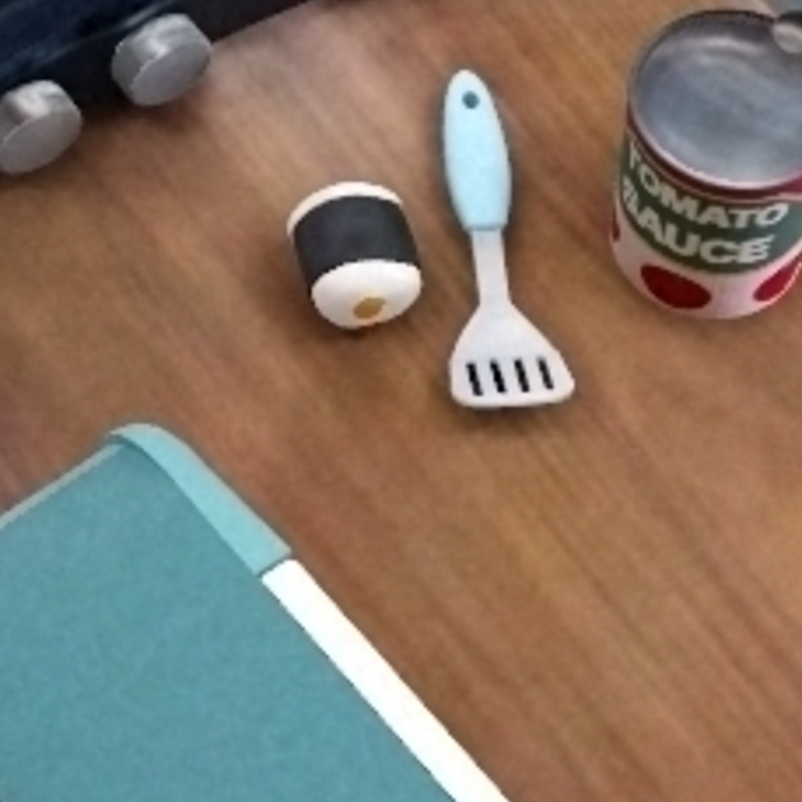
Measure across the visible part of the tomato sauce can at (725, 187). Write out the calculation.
Real span ~ 9.3 cm
Opposite edges: (709, 317), (748, 11)
Span in pixels = sqrt((748 - 709)**2 + (317 - 11)**2) = 308 px
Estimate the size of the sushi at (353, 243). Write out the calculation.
Real span ~ 4.1 cm
Opposite edges: (334, 186), (379, 321)
Span in pixels = sqrt((379 - 334)**2 + (321 - 186)**2) = 142 px
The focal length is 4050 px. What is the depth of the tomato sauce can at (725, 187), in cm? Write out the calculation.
Distance = focal length * real span / span in pixels = 4050 * 9.3 / 308 = 122.3 cm
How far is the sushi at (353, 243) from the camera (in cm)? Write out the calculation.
Distance = focal length * real span / span in pixels = 4050 * 4.1 / 142 = 116.9 cm
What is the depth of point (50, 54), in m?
1.177
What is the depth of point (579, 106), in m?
1.244
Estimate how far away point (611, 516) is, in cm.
116.3
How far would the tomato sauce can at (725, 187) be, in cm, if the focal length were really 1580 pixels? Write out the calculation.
Distance = focal length * real span / span in pixels = 1580 * 9.3 / 308 = 47.7 cm
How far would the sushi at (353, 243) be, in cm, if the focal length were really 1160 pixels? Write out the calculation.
Distance = focal length * real span / span in pixels = 1160 * 4.1 / 142 = 33.5 cm
